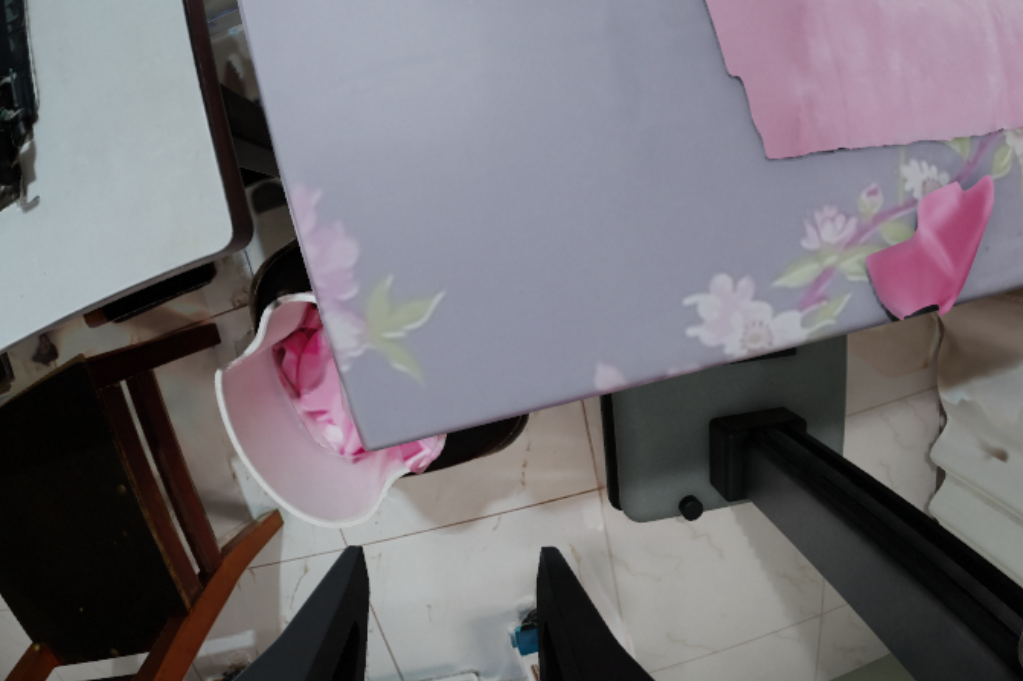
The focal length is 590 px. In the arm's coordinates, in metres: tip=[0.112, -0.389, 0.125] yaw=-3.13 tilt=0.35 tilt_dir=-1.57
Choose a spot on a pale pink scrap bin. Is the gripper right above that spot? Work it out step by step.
Pale pink scrap bin: at (241, 401)
Where the gripper would land: (459, 387)
Gap right in the image ≈ -0.179 m
Gap up in the image ≈ -0.058 m
Image right, in the arm's axes = (cos(yaw), sin(yaw)) = (cos(-3.13), sin(-3.13)) = (-1.000, -0.012)
Image up, in the arm's axes = (-sin(yaw), cos(yaw)) = (0.012, -1.000)
Move = gap right × image right + gap up × image up = -0.179 × (-1.000, -0.012) + (-0.058) × (0.012, -1.000) = (0.178, 0.060) m
New position = tip + move = (0.112, -0.389) + (0.178, 0.060) = (0.290, -0.329) m
Length of the move = √(0.178² + 0.060²) = 0.188 m
Lined up (within 0.02 m)? 0.188 ≥ 0.02, so no
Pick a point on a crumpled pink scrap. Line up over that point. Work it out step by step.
Crumpled pink scrap: at (936, 246)
Where the gripper would land: (459, 387)
Gap right in the image ≈ 0.161 m
Gap up in the image ≈ 0.076 m
Image right, in the arm's axes = (cos(yaw), sin(yaw)) = (cos(-3.13), sin(-3.13)) = (-1.000, -0.012)
Image up, in the arm's axes = (-sin(yaw), cos(yaw)) = (0.012, -1.000)
Move = gap right × image right + gap up × image up = 0.161 × (-1.000, -0.012) + 0.076 × (0.012, -1.000) = (-0.160, -0.078) m
New position = tip + move = (0.112, -0.389) + (-0.160, -0.078) = (-0.048, -0.467) m
Length of the move = √((-0.160)² + (-0.078)²) = 0.178 m
Already lined up (within 0.02 m)? 0.178 ≥ 0.02, so no
